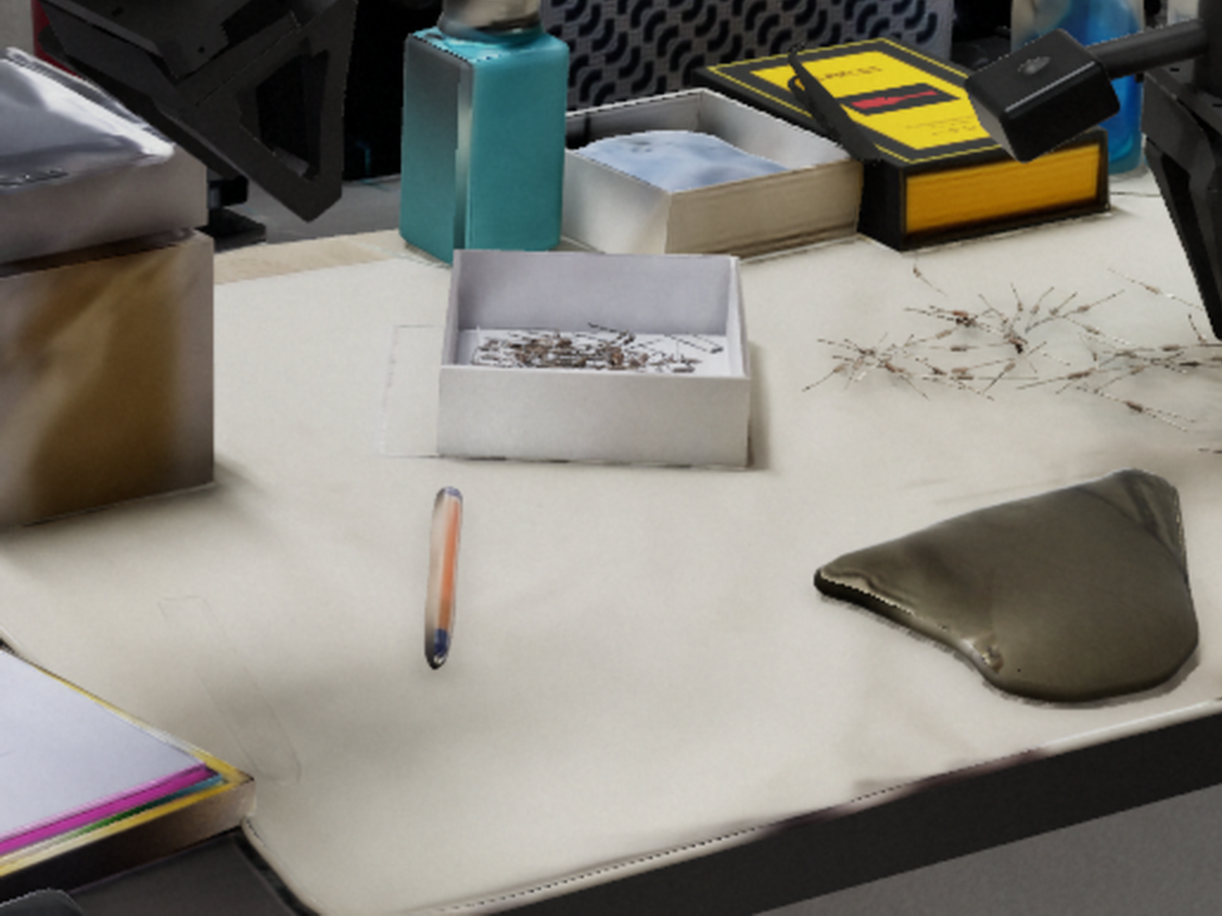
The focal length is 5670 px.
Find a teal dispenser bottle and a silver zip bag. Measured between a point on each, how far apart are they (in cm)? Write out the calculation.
Teal dispenser bottle: pixel (473, 98), depth ≈ 216.5 cm
Silver zip bag: pixel (58, 124), depth ≈ 191.3 cm
Gap across the image ≈ 12.2 cm
Depth gap = 216.5 - 191.3 = 25.2 cm
Distance = √(gap across the image² + depth gap²) = √(12.2² + 25.2²) = 28.0 cm
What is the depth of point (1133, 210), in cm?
231.3
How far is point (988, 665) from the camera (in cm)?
184.1
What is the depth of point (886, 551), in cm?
190.8
